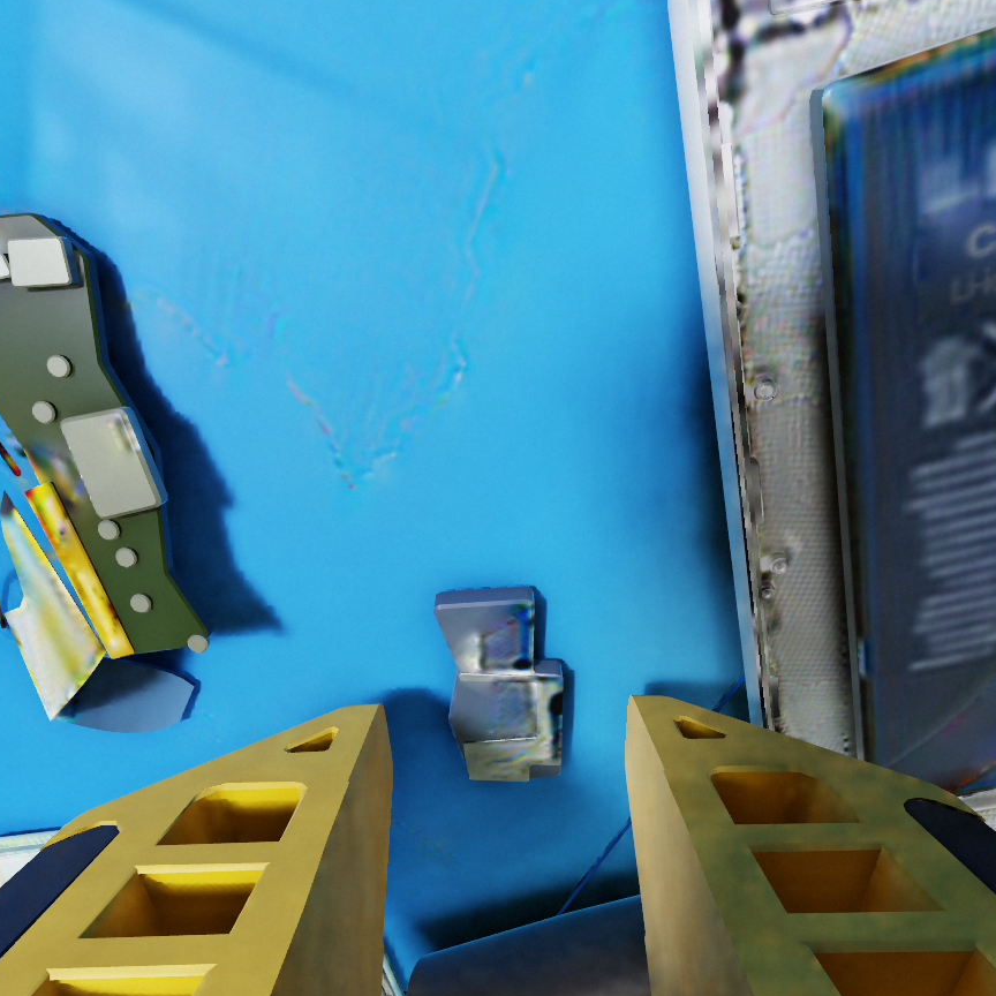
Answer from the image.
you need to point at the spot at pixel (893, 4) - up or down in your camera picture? up
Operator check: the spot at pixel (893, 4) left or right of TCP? right
